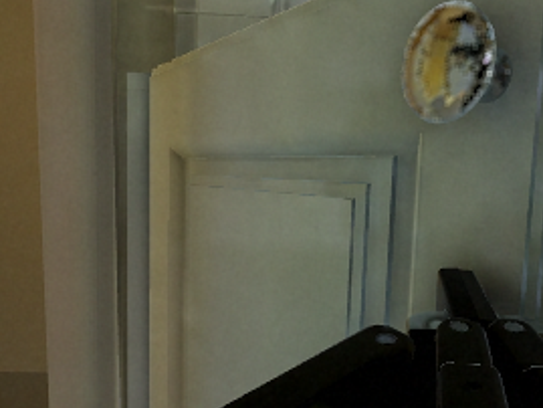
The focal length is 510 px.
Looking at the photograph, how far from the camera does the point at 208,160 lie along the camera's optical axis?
14.24 inches

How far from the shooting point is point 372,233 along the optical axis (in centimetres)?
21.3

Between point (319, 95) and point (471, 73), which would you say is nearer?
point (471, 73)

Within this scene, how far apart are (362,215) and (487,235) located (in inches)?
2.59

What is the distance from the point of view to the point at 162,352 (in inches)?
17.04

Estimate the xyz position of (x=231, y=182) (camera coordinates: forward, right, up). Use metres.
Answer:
(0.325, -0.024, 0.013)

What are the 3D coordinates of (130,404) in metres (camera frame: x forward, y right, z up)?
(0.482, -0.127, -0.183)

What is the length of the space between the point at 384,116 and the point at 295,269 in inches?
3.70

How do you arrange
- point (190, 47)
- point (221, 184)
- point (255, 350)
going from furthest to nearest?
point (190, 47) → point (221, 184) → point (255, 350)

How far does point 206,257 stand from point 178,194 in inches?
3.06

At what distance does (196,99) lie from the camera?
366 mm

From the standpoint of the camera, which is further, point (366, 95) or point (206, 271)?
point (206, 271)

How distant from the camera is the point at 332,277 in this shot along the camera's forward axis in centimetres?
23.1

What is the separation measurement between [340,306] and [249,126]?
124mm

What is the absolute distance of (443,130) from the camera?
6.88 inches

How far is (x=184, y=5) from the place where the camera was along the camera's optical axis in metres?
0.752

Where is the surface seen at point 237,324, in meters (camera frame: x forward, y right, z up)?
(0.315, -0.020, -0.073)

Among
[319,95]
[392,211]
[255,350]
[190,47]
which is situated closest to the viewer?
[392,211]

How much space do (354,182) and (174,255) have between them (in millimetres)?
228

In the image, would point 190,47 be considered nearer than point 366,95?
No

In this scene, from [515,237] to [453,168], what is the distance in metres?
0.034

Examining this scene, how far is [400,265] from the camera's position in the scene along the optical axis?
0.203m

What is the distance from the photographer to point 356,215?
0.718 ft
